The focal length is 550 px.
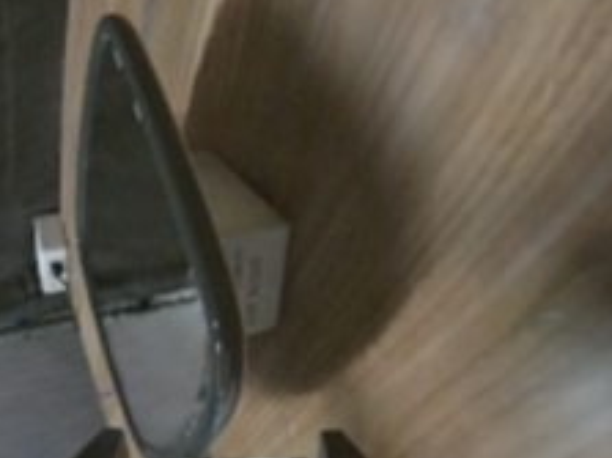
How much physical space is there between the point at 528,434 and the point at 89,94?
0.646 feet

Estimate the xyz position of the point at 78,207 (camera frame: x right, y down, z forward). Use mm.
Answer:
(-119, -10, 271)

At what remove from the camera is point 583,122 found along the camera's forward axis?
0.334 feet

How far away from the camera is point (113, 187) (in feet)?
0.647

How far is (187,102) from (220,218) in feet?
0.320

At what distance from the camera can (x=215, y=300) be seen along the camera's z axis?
124 millimetres

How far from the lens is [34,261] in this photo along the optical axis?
3.041 feet

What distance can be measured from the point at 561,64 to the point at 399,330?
93 millimetres

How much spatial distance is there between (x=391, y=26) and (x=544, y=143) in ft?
0.186

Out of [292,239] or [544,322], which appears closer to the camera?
[544,322]

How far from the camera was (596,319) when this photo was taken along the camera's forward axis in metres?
0.107

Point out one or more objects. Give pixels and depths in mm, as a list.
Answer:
- white power socket box [48, 264]: 811 mm
- black hand mirror [155, 374]: 192 mm

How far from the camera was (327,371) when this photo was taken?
206 millimetres

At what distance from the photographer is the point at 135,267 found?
187 millimetres

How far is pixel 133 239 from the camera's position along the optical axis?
183mm

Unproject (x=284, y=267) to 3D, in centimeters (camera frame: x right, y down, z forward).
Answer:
(-0.9, 1.5, 21.8)
